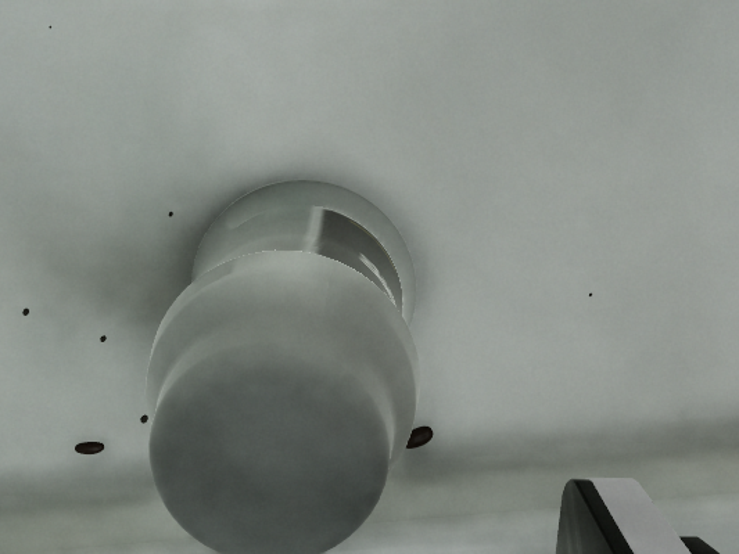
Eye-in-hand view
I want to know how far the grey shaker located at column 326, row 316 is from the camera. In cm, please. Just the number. 9.8
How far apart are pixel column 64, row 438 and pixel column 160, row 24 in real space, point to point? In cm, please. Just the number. 8.8
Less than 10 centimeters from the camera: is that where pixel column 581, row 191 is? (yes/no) no
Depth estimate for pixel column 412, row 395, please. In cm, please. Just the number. 10.6
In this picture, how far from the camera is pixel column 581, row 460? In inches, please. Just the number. 6.4
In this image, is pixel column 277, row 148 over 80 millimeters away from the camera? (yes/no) yes
